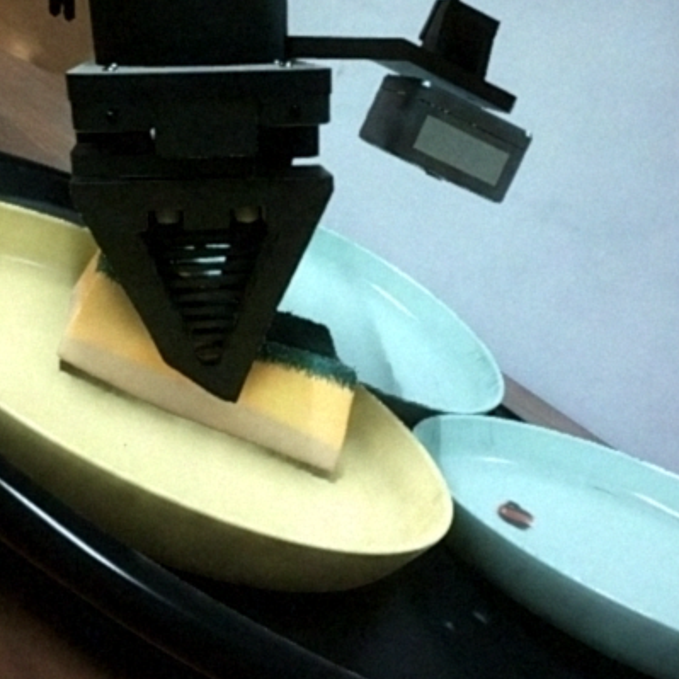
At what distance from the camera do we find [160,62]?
0.219 meters

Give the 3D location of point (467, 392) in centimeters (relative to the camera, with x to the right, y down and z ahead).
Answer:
(6.7, 2.8, 44.7)

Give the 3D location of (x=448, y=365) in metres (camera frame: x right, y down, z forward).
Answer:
(0.061, 0.014, 0.471)

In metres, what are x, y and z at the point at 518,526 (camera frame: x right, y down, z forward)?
(0.066, 0.069, 0.313)

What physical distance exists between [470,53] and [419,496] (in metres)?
0.145

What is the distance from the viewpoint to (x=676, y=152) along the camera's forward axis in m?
0.691

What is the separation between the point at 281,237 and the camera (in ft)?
0.749

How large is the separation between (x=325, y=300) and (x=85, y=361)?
0.232 metres

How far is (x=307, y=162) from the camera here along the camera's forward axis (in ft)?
2.889

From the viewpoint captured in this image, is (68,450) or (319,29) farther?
(319,29)

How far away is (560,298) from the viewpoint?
72.9 cm

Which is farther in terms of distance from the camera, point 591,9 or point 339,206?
point 339,206

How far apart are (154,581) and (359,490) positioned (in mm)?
144

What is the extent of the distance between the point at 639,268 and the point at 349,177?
11.91 inches

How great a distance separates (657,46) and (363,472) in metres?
0.571

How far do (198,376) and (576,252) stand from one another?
0.542 meters

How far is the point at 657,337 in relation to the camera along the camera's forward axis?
0.685 metres

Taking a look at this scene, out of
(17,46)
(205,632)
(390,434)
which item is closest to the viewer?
(205,632)

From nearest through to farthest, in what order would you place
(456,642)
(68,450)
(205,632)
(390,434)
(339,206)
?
1. (205,632)
2. (68,450)
3. (456,642)
4. (390,434)
5. (339,206)

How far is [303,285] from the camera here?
1.513 ft

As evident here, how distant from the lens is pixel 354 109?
85.7 cm

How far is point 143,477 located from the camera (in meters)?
0.207
